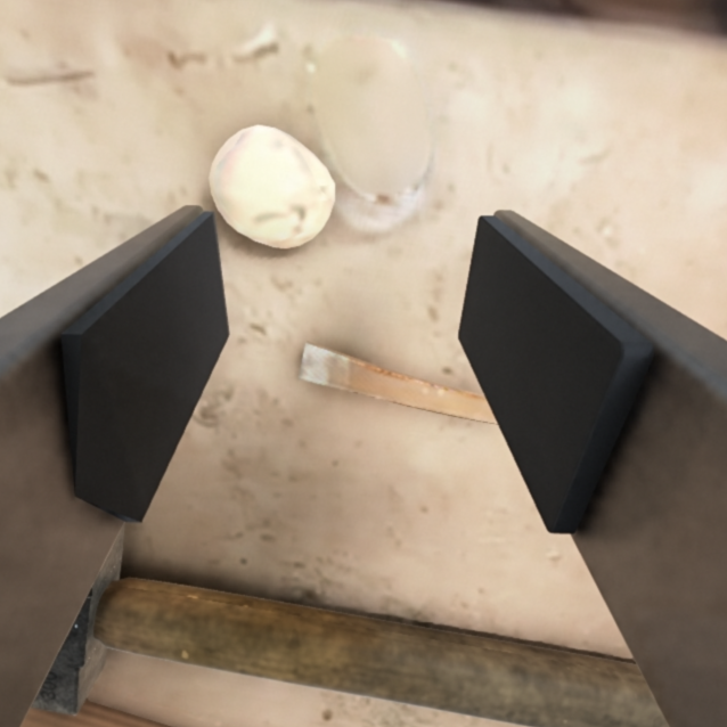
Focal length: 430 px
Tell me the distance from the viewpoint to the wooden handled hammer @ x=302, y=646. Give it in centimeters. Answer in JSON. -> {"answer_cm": 15.7}
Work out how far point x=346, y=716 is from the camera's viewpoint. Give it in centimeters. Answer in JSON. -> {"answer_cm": 18.9}
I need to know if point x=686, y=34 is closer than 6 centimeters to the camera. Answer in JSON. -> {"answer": false}
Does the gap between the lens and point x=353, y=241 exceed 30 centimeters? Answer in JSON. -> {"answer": false}
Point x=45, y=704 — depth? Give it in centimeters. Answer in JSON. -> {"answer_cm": 15.5}
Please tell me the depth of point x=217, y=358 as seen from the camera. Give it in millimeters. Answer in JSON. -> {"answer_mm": 87}
